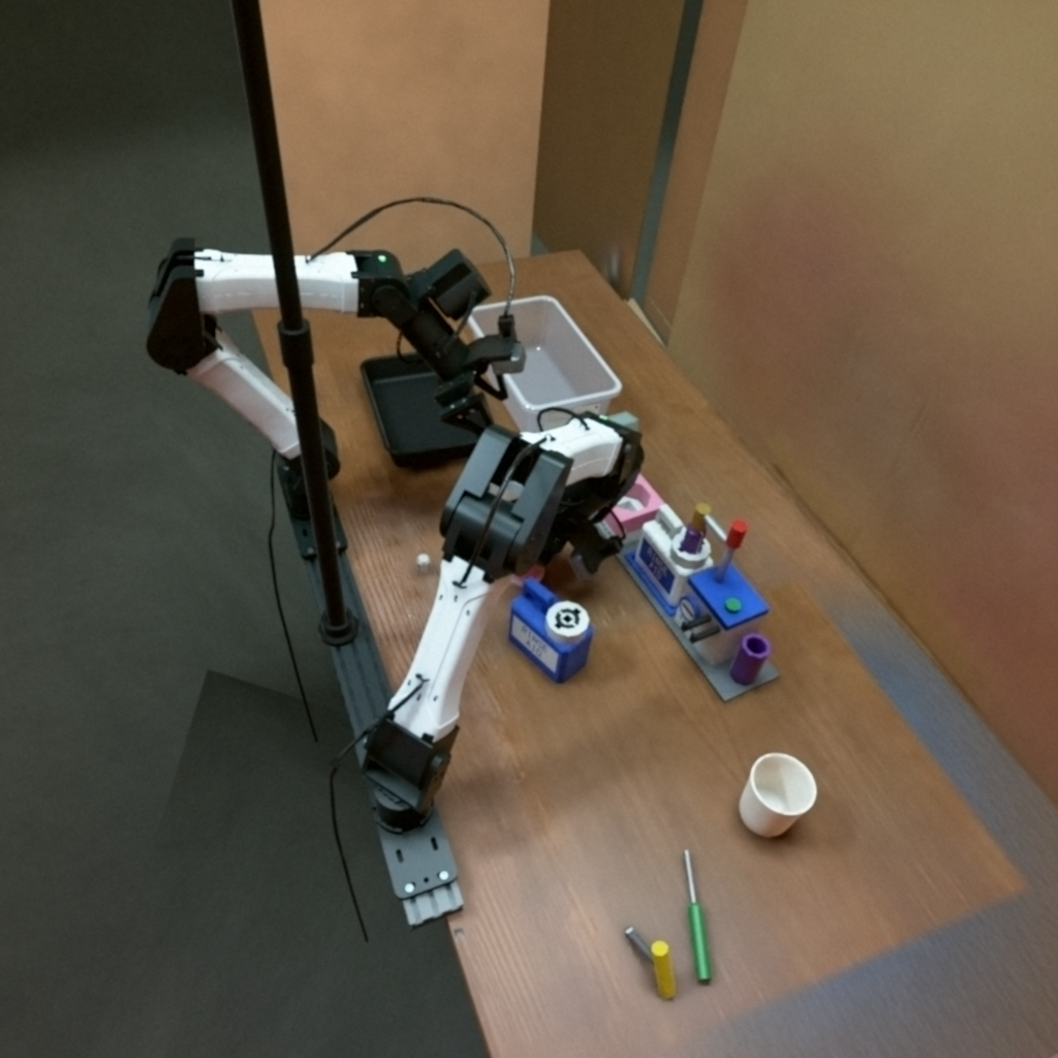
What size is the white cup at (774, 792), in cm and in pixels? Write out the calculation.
Real size ~ 10.0 cm
Edges: (745, 822), (802, 765)
Size in pixels = sqrt((802 - 745)**2 + (822 - 765)**2) = 81 px
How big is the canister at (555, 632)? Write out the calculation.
Real size ~ 13.0 cm
Edges: (516, 597), (586, 661)
Size in pixels = sqrt((586 - 516)**2 + (661 - 597)**2) = 95 px
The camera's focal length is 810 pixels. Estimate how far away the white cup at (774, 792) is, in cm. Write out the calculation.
Depth = focal length * real size / size in pixels = 810 * 10.0 / 81 = 100.0 cm
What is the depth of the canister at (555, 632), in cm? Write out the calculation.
Depth = focal length * real size / size in pixels = 810 * 13.0 / 95 = 110.8 cm
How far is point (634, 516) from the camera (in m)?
1.234
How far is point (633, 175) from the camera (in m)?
1.617
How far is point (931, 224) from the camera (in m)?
0.998
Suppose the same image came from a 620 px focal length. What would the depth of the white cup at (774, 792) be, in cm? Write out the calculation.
Depth = focal length * real size / size in pixels = 620 * 10.0 / 81 = 76.5 cm
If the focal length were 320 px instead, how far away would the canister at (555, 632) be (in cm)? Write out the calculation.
Depth = focal length * real size / size in pixels = 320 * 13.0 / 95 = 43.8 cm
